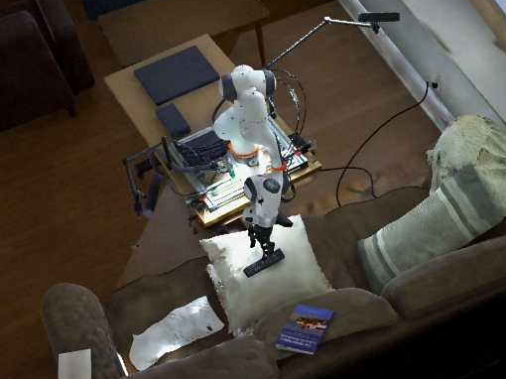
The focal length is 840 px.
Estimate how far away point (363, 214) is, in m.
3.973
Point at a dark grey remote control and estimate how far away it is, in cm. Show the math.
Location: (250, 270)
Edge pixels: (245, 274), (282, 252)
Apparent size = √((282 - 245)² + (274 - 252)²) = 43 px
Actual size ≈ 17.9 cm
Depth = focal length · actual size / apparent size = 840 · 17.9 / 43 = 349.7 cm
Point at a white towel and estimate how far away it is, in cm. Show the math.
Location: (167, 338)
Edge pixels: (129, 355), (213, 311)
Apparent size = √((213 - 129)² + (355 - 311)²) = 95 px
Actual size ≈ 40.4 cm
Depth = focal length · actual size / apparent size = 840 · 40.4 / 95 = 357.2 cm
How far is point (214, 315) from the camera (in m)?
3.676
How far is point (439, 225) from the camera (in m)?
3.579
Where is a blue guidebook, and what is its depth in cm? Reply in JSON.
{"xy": [316, 320], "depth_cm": 320.1}
